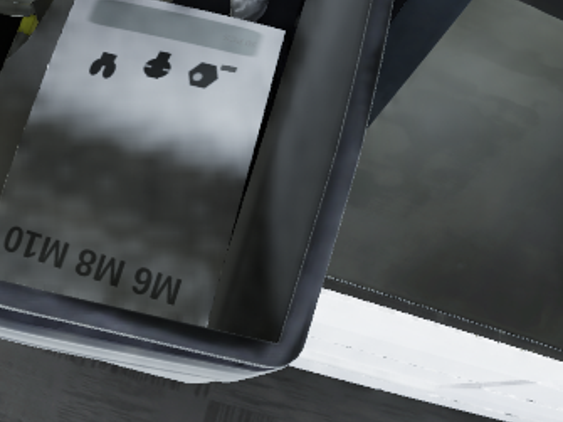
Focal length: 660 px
The direct distance between pixel (555,96) and the printed box at pixel (135,189) works out to 426 millimetres.
The direct distance between pixel (363,279) and pixel (466,26) works out to 262 millimetres.
The direct distance between pixel (229,411) and pixel (155,352) works out to 1222 millimetres.
The direct distance between pixel (543,168) and pixel (321,150) works out to 434 millimetres.
Pixel (543,168) appears at a camera distance of 550 millimetres.
The range from the camera to pixel (363,279) is 489 millimetres.
The scene depth at the printed box at pixel (135,189) is 324 millimetres.
From the lens, pixel (321,150) is about 177 millimetres away.
